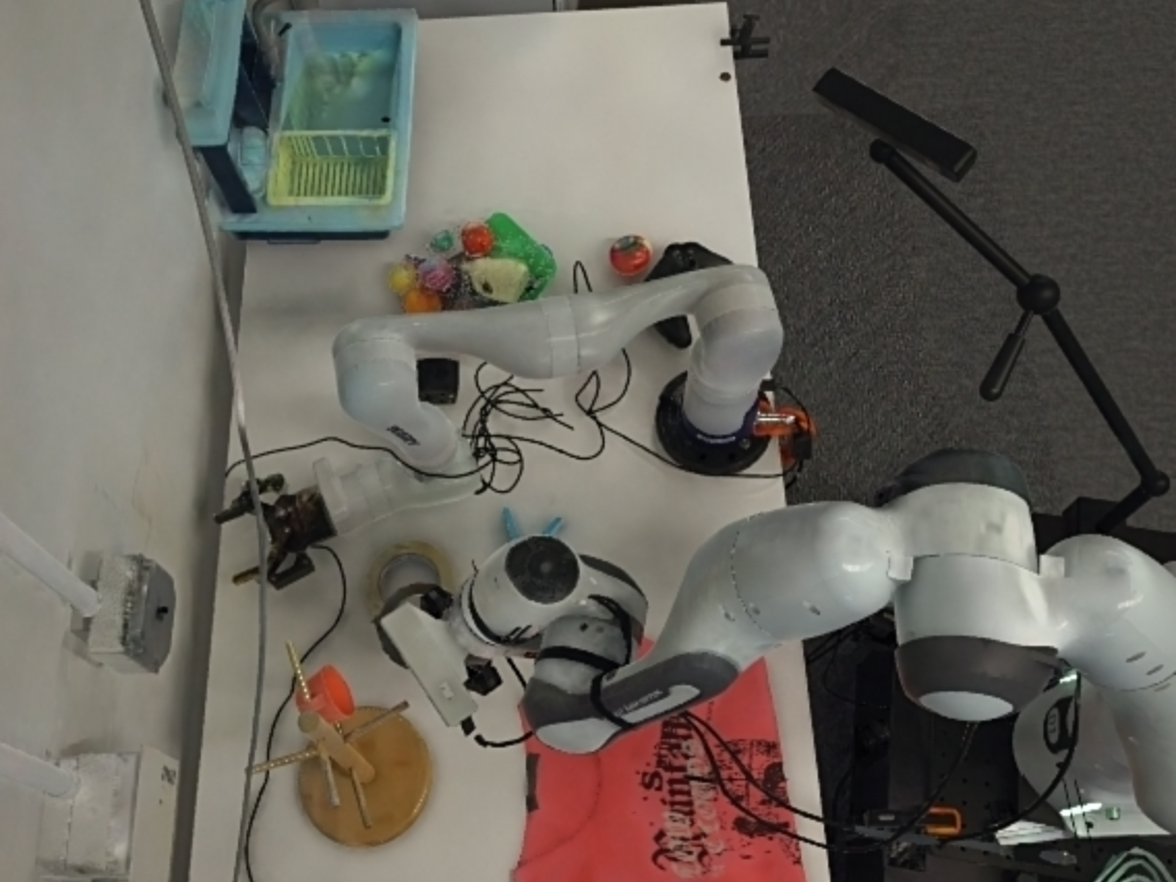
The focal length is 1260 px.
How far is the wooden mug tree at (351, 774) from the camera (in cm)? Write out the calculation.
Actual span ≈ 16.1 cm
Edges: (310, 819), (403, 718)
Span in pixels = √((403 − 310)² + (819 − 718)²) = 137 px
Depth = focal length × actual span ÷ span in pixels = 1260 × 16.1 ÷ 137 = 148.1 cm
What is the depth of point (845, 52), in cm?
292.0
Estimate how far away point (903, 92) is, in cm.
286.0
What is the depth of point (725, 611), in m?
1.058
